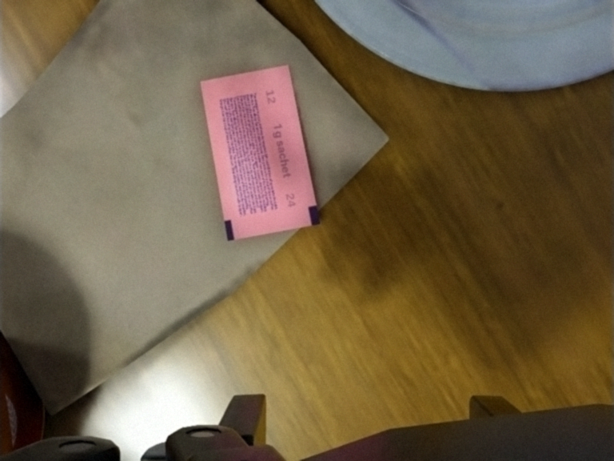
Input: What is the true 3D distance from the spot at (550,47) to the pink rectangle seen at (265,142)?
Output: Roughly 111 millimetres.
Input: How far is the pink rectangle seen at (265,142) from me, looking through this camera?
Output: Roughly 274 millimetres.
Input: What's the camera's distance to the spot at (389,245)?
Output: Roughly 279 millimetres.
